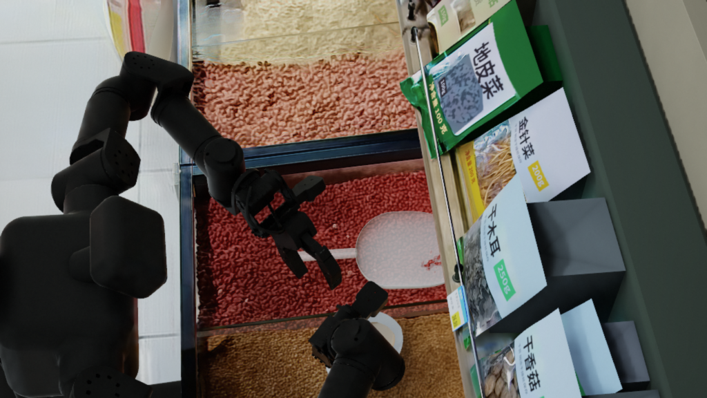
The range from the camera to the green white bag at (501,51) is 6.9 feet.
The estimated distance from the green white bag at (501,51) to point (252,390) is 2.8 feet.
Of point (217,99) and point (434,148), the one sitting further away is point (217,99).
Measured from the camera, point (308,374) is 7.7 feet away.
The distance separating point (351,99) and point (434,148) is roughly 2.4 feet.
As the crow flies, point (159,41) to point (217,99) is 2.6 feet.
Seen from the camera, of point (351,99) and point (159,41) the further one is point (159,41).
